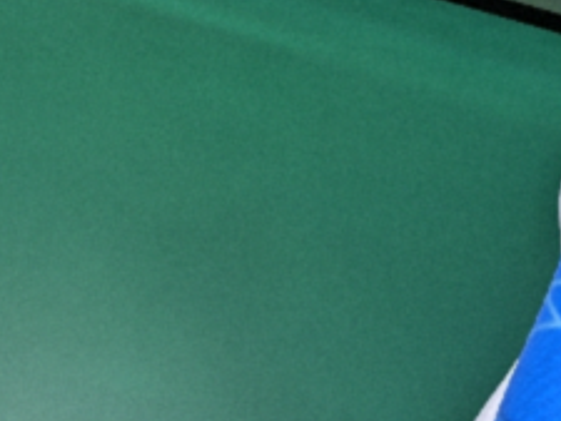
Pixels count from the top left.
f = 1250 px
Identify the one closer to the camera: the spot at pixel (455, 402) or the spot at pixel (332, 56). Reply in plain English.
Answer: The spot at pixel (455, 402) is nearer.
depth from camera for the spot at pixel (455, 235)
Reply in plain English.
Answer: Looks like 0.332 m.
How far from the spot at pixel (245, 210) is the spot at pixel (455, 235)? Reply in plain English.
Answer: They're about 0.056 m apart.
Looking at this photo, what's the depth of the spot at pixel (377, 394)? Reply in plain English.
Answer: Its depth is about 0.302 m.
